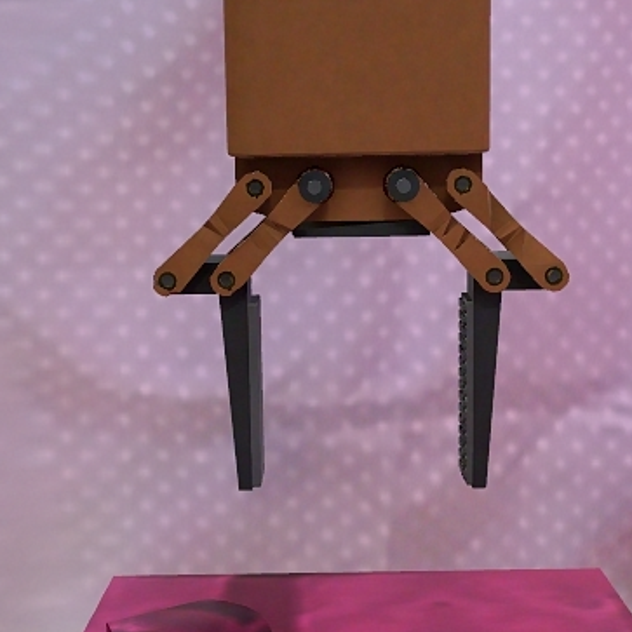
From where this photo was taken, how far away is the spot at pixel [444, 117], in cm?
41.0 cm.
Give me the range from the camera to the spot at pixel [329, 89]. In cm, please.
40.9 cm.
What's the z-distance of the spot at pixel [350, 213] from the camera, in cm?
42.4 cm.
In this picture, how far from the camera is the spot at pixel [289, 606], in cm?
39.8 cm.
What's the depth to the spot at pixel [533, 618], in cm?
38.3 cm.
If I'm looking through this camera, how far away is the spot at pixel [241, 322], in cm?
43.1 cm.
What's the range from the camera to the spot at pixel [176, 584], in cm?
42.2 cm.
